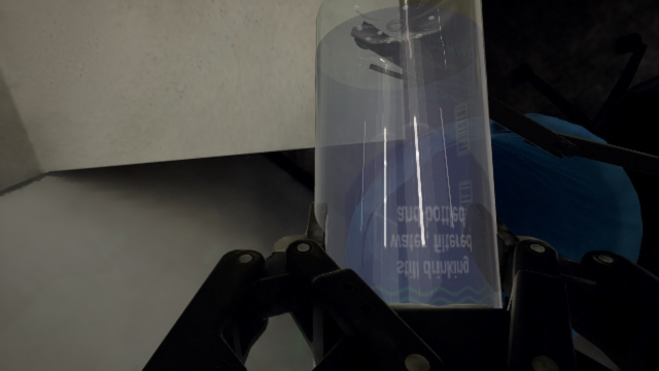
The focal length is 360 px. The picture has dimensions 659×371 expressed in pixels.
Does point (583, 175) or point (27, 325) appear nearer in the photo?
point (27, 325)

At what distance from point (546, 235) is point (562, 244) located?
0.054 m

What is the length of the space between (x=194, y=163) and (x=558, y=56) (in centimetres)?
130.8

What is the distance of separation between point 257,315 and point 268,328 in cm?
64.7

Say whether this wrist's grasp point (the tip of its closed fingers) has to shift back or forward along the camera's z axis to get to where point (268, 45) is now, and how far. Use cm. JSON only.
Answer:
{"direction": "forward", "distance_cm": 36.7}

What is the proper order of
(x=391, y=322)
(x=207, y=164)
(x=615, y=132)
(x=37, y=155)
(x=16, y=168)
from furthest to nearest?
(x=207, y=164) → (x=615, y=132) → (x=37, y=155) → (x=16, y=168) → (x=391, y=322)

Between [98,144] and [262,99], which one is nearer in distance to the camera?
[262,99]

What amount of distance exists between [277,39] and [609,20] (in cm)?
133.1

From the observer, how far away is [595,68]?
132.4cm

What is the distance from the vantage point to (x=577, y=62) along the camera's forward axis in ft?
4.330

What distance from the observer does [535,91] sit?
4.469 feet

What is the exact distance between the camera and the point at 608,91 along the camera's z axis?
1350 mm

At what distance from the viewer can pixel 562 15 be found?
1.269m

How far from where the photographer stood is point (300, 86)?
0.557 metres

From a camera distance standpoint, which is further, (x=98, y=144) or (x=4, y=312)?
(x=98, y=144)

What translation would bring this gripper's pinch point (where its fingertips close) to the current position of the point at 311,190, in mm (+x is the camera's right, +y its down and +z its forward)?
(-101, 4, 1249)

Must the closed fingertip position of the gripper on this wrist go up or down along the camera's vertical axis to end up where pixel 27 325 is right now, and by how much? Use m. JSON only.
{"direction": "down", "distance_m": 0.159}

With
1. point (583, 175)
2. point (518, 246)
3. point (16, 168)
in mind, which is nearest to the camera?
point (518, 246)

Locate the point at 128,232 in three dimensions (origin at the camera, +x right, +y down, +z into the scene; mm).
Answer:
(-368, 86, 664)

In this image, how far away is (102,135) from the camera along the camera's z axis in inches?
23.67

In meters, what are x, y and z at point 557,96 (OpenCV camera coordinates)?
(0.786, -0.307, 1.252)

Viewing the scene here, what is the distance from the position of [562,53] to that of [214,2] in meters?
1.297

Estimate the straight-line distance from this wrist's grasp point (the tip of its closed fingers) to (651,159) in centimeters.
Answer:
42.9

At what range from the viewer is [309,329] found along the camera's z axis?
0.117 metres

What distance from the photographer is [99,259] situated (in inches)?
22.97

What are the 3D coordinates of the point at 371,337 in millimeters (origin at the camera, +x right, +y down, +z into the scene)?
(9, 33, 78)

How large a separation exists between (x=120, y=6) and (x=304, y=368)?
680mm
